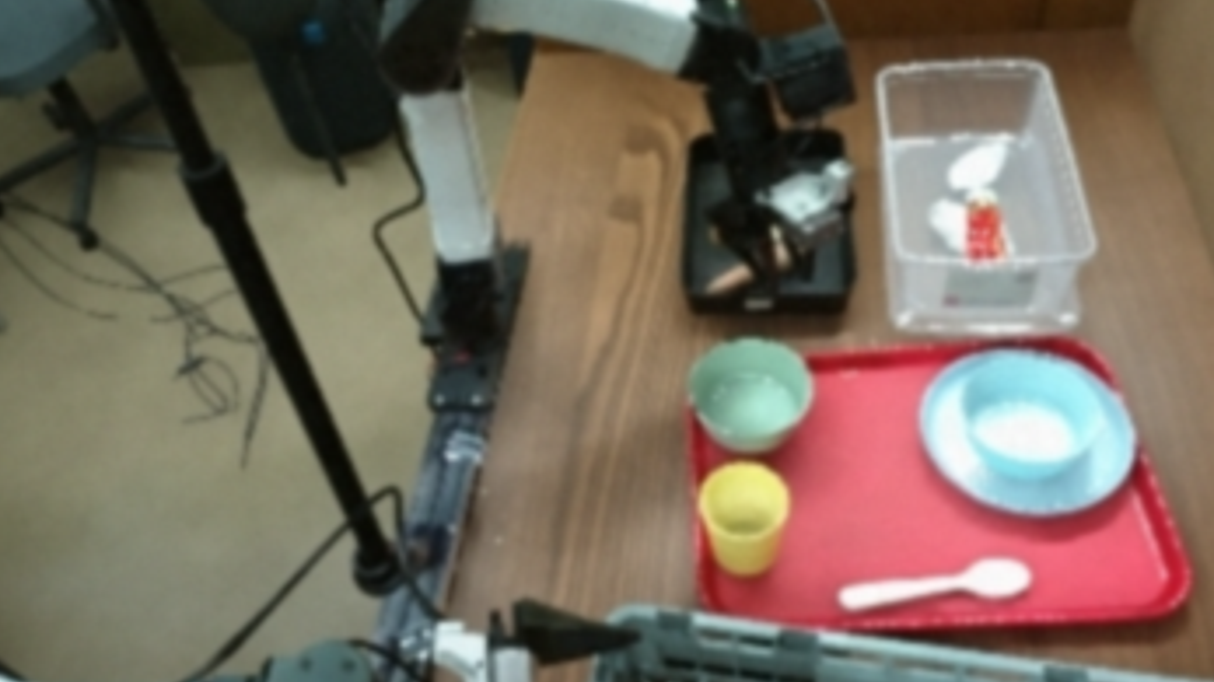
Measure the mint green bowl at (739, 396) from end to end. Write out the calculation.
Physical span: about 11.8 cm
Endpoints: (690, 395), (810, 395)
Span in the image = 810 - 690 = 120 px
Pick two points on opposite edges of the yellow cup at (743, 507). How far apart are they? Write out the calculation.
Physical span: about 9.5 cm
Endpoints: (743, 465), (743, 573)
Span in the image = 573 - 465 = 108 px
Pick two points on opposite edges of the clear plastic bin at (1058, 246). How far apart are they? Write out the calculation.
Physical span: about 20.5 cm
Endpoints: (889, 200), (1077, 179)
Span in the image = sqrt((1077 - 889)^2 + (200 - 179)^2) = 189 px
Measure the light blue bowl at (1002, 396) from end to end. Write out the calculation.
Physical span: about 12.3 cm
Endpoints: (979, 367), (1073, 461)
Span in the image = sqrt((1073 - 979)^2 + (461 - 367)^2) = 133 px
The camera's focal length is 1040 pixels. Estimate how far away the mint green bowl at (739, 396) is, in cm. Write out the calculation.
Depth = focal length * physical span / span in the image = 1040 * 11.8 / 120 = 102.3 cm
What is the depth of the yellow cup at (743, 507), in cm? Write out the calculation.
Depth = focal length * physical span / span in the image = 1040 * 9.5 / 108 = 91.5 cm
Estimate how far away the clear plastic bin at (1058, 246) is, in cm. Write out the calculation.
Depth = focal length * physical span / span in the image = 1040 * 20.5 / 189 = 112.8 cm
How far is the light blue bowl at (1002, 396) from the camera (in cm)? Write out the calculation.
Depth = focal length * physical span / span in the image = 1040 * 12.3 / 133 = 96.2 cm
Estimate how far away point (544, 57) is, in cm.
152.4
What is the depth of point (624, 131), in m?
1.385
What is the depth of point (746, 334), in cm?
112.5
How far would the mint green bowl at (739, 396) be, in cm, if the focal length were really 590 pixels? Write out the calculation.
Depth = focal length * physical span / span in the image = 590 * 11.8 / 120 = 58.0 cm
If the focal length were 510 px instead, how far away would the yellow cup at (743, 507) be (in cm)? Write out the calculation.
Depth = focal length * physical span / span in the image = 510 * 9.5 / 108 = 44.9 cm
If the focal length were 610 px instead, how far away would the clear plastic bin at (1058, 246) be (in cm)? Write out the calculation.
Depth = focal length * physical span / span in the image = 610 * 20.5 / 189 = 66.2 cm
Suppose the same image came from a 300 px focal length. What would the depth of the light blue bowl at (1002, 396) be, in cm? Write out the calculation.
Depth = focal length * physical span / span in the image = 300 * 12.3 / 133 = 27.7 cm
